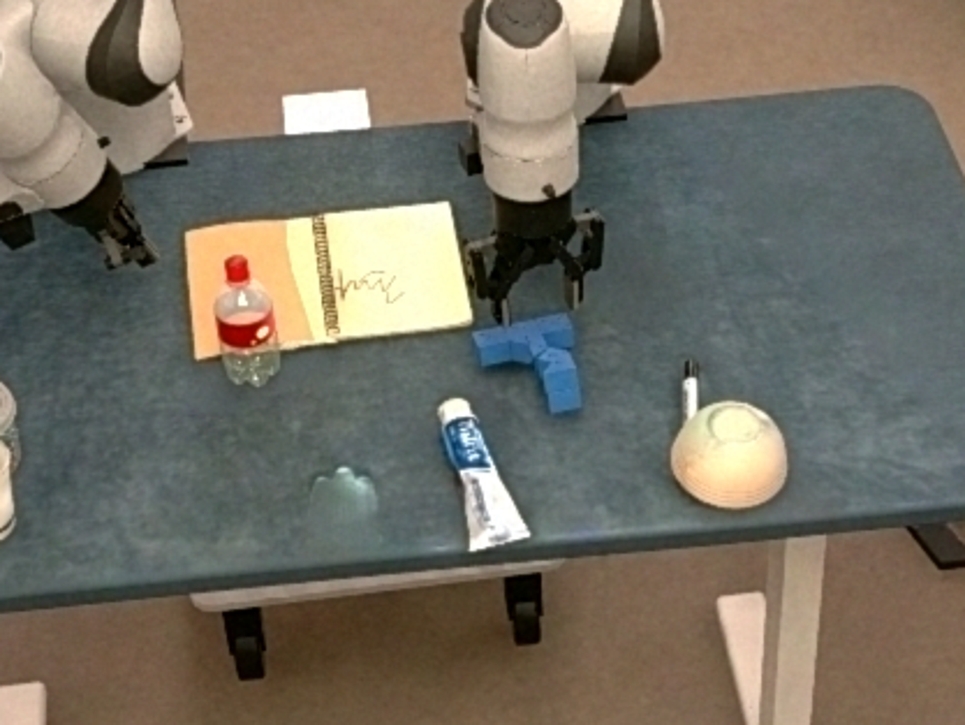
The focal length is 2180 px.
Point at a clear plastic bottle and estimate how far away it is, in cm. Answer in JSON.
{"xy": [241, 357], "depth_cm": 214.8}
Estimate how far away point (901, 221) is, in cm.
239.8
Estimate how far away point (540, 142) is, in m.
1.966
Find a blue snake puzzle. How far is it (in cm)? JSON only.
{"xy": [538, 348], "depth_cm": 217.9}
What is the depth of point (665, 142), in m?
2.497
